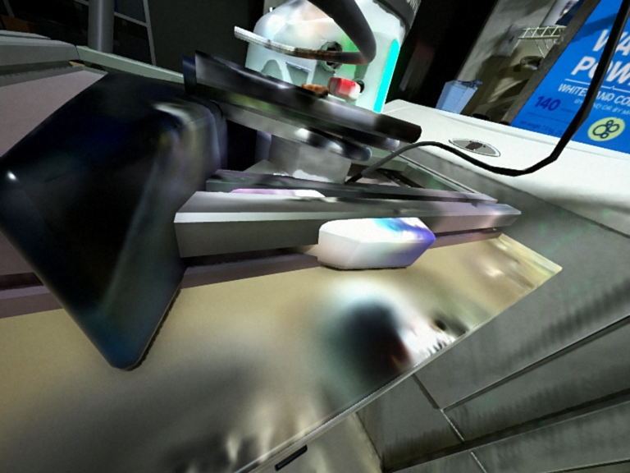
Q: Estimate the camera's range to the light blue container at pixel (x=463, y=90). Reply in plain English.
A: Its depth is about 506 millimeters.
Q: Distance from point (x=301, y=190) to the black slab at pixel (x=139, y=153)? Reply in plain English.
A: About 66 millimeters, straight-line.
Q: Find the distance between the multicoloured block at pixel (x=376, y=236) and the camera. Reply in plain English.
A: The multicoloured block at pixel (x=376, y=236) sits about 90 millimeters away.
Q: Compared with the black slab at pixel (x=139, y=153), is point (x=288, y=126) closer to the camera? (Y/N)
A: N
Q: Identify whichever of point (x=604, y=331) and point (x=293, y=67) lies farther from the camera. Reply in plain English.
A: Point (x=604, y=331) is farther.
